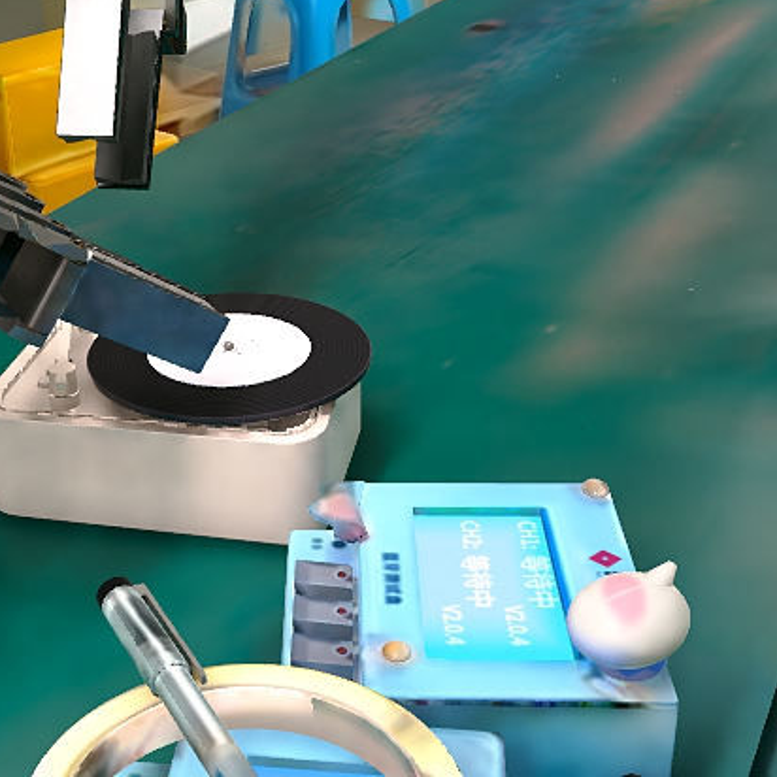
Q: Depth of the silver pen from the viewer in millimetres?
A: about 337 mm
Q: Estimate the white figurine's real width, not how big it looks in the image. [millimetres]
A: about 29 mm
Q: need distance the silver pen at (131, 617) to the white figurine at (634, 602)
[millimetres]
A: about 120 mm
Q: How far is the white figurine from where the picture was taken in millimetres?
A: about 331 mm
